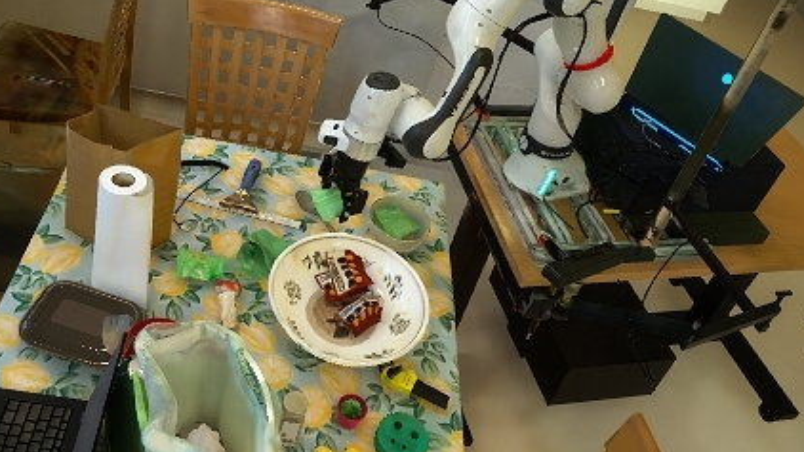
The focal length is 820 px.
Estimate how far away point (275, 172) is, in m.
1.994
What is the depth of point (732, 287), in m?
1.741
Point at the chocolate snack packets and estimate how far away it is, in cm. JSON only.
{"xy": [343, 266], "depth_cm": 174.5}
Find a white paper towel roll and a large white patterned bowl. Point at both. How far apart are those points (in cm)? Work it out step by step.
White paper towel roll: at (117, 226), depth ≈ 148.8 cm
Large white patterned bowl: at (410, 325), depth ≈ 165.3 cm
Difference across the image ≈ 59.2 cm
Depth difference = 165.3 - 148.8 = 16.5 cm
Distance = √(difference across the image² + depth difference²) = √(59.2² + 16.5²) = 61.5 cm
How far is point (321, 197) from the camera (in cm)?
179.3
